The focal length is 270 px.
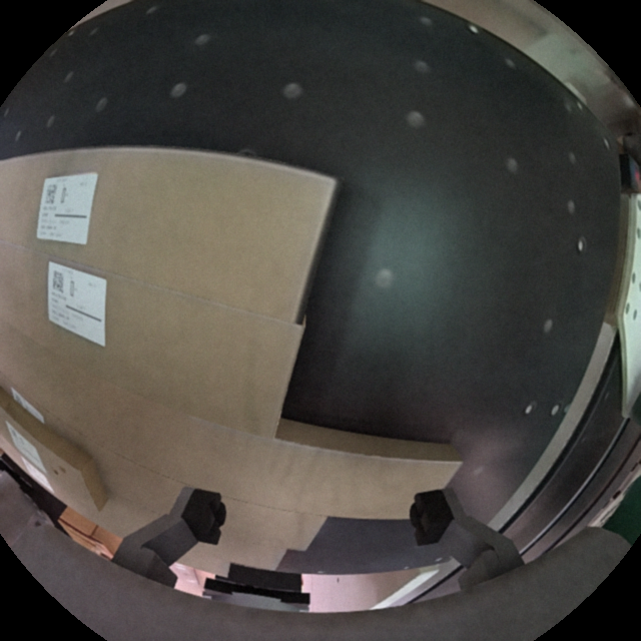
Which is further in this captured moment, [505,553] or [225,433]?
[225,433]

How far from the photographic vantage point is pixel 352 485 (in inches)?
5.95

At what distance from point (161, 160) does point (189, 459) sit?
174mm

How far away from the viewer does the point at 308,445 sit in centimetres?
14.0

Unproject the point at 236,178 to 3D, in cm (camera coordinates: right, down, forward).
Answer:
(-3.7, -6.2, 10.1)

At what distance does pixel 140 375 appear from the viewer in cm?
12.5

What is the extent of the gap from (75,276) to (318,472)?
0.19 metres

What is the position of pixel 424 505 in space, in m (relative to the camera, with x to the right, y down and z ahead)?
(0.038, 0.067, 0.075)

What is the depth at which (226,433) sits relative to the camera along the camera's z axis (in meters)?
0.14

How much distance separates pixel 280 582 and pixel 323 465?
0.36 meters

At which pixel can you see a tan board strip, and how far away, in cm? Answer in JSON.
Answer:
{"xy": [254, 208], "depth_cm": 10.5}

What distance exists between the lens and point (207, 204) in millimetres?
104

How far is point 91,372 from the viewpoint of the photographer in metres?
0.12

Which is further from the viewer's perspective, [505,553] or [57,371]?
[57,371]

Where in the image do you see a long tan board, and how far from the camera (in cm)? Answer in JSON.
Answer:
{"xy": [228, 455], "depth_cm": 14.1}

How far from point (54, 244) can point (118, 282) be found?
0.07 metres

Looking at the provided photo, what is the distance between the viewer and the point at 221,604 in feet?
0.11

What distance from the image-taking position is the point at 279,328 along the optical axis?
0.394 feet

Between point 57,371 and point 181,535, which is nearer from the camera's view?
point 181,535
